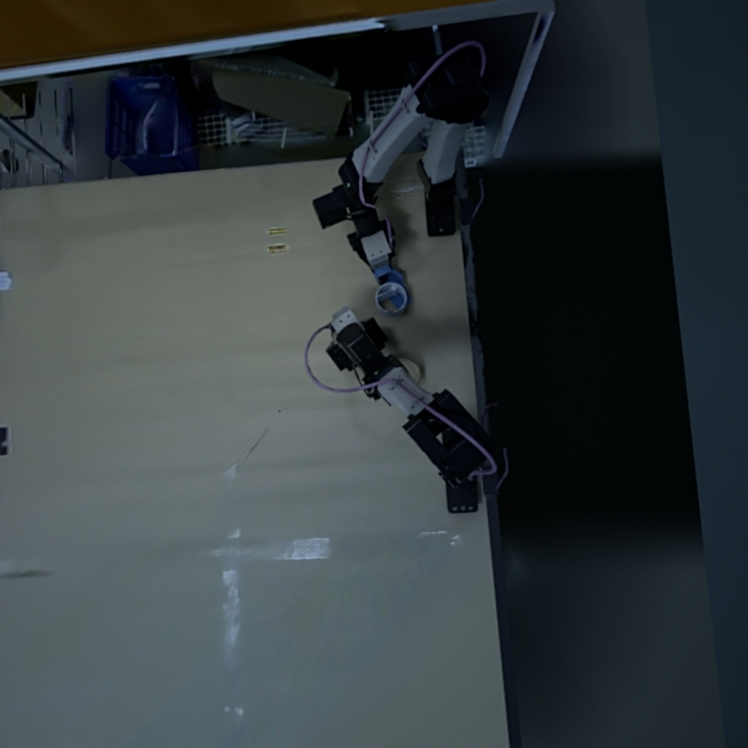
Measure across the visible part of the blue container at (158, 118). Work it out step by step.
Physical size ≈ 35.7 cm
Edge pixels: (105, 126), (195, 126)
Size in the image = 195 − 105 = 90 px
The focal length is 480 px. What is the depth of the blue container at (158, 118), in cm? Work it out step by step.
Distance from the camera = focal length × physical size ÷ size in the image = 480 × 35.7 ÷ 90 = 190.4 cm
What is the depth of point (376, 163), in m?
0.890
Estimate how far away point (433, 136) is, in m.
0.937
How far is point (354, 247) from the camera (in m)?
1.071
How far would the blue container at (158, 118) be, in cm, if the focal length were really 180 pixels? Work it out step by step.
Distance from the camera = focal length × physical size ÷ size in the image = 180 × 35.7 ÷ 90 = 71.4 cm
